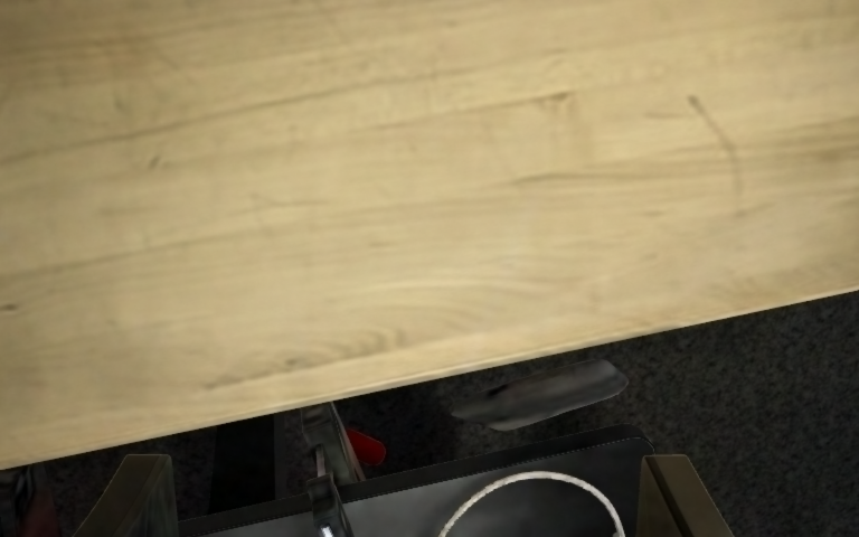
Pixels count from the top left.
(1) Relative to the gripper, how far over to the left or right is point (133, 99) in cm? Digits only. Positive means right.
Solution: -14.0
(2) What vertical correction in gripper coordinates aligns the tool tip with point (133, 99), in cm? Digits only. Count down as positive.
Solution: -4.3
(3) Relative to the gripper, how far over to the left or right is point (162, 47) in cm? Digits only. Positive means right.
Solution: -12.4
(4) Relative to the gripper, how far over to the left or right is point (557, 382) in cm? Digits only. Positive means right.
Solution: 8.1
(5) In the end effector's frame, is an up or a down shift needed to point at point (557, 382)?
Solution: down
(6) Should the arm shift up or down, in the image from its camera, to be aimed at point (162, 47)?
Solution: up
